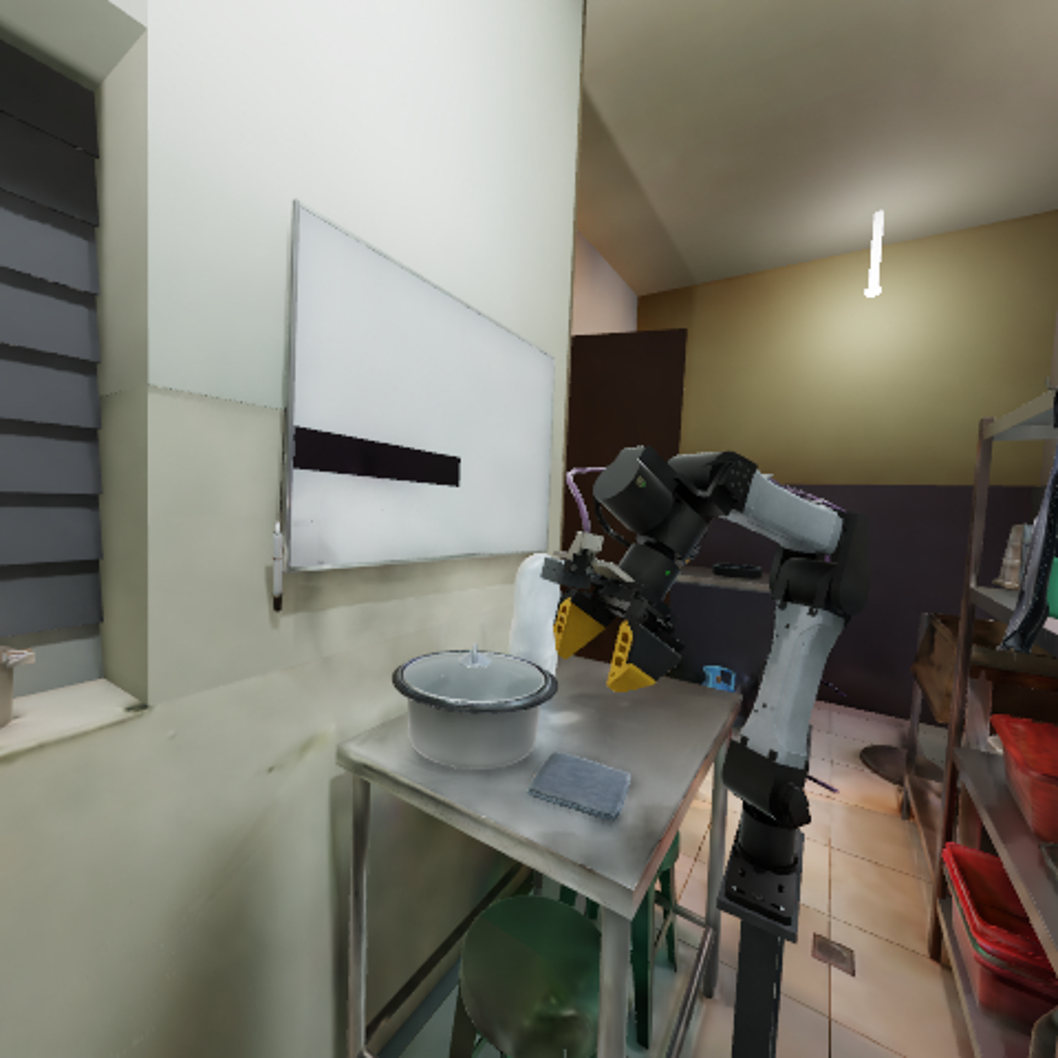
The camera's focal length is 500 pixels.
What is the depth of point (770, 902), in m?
0.569
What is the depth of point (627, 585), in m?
0.493
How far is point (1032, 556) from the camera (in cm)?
82.9
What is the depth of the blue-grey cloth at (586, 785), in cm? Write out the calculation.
True size ~ 14.1 cm
Edge pixels: (538, 771), (625, 798)
Size in pixels = sqrt((625 - 538)**2 + (798 - 771)**2) = 91 px
Distance = focal length * true size / size in pixels = 500 * 14.1 / 91 = 77.5 cm
